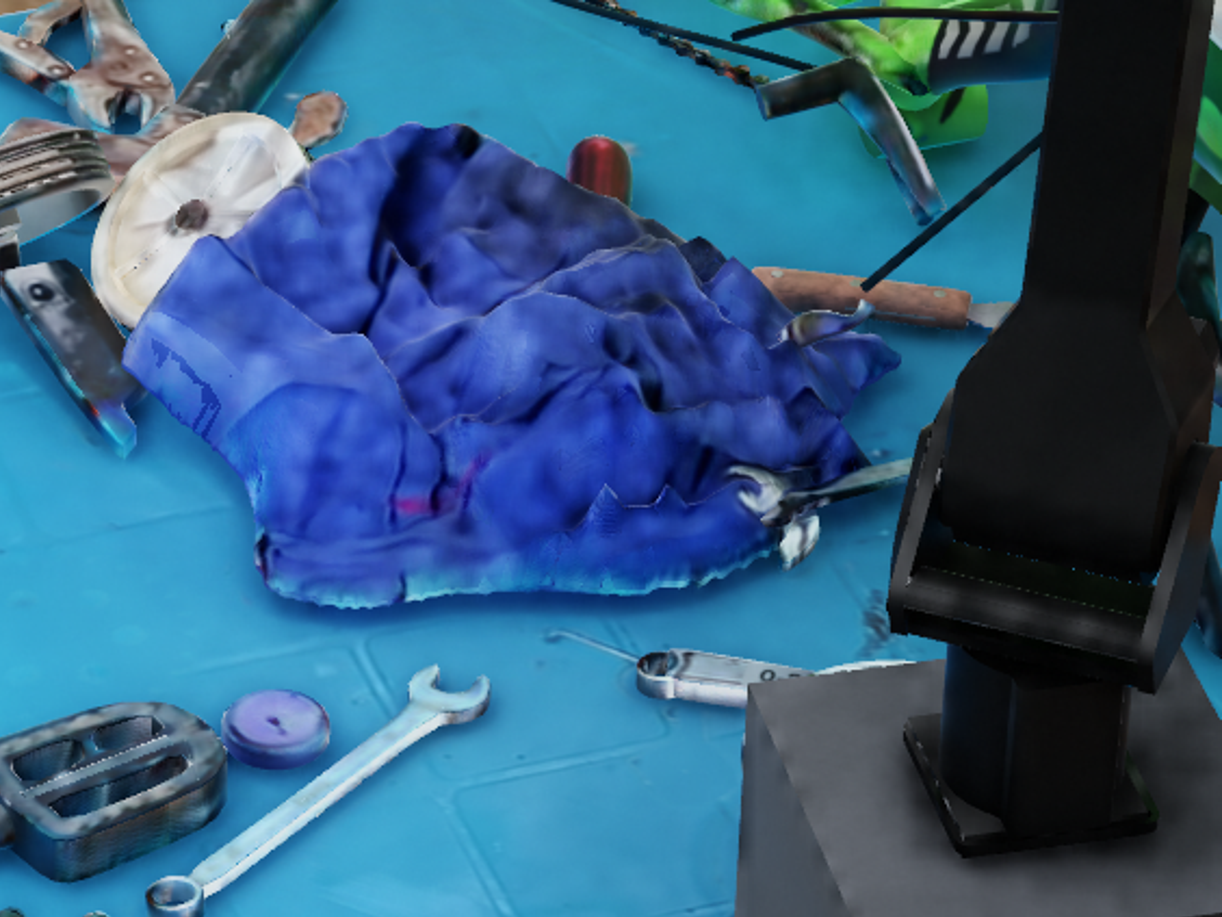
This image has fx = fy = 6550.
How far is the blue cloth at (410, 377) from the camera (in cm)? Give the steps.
Physical size ~ 25.0 cm
Edges: (178, 265), (771, 551)
Size in the image = sqrt((771 - 178)**2 + (551 - 265)**2) = 658 px
Distance from the camera = focal length * physical size / size in the image = 6550 * 25.0 / 658 = 248.9 cm
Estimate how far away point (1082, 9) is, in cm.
189.5
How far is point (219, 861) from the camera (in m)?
2.293
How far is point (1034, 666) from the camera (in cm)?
197.4
